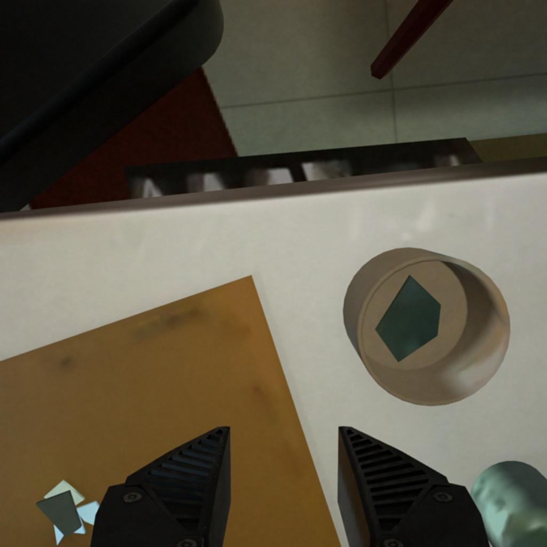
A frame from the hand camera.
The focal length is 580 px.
The camera is separated from the dark green pentagonal slab near (408, 335) by 26.1 centimeters.
From the look of it, point (396, 391) is 22.3 centimeters from the camera.
Comparing how far the red stool near (405, 43) and the pale flat quadrilateral near (64, 486) are from the camera, the farther is the red stool.
Relative to the camera, the brown cup near (483, 347) sits at a depth of 23.7 centimeters.
